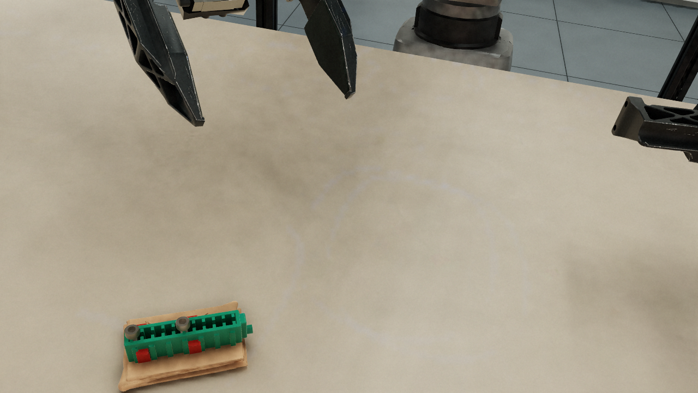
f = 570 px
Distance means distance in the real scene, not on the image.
Could you work out the distance between the spot at [325, 204] and the spot at [692, 225]? No need to be exact.
9 in
Tell me the distance from the viewpoint to the spot at [137, 284]. No need to be exact.
10 in
distance from camera to the spot at [415, 271]? No need to be exact.
11 in
The spot at [133, 169] vs the spot at [385, 319]: how much deeper into the scene is the first? No need to be exact.
3 in
Is the spot at [14, 286] nearer than 6.3 in to the camera or not?
No
More than 6.7 in between the camera and the spot at [325, 204]?
Yes
i need the depth for the spot at [692, 225]
No need to be exact.
13 in
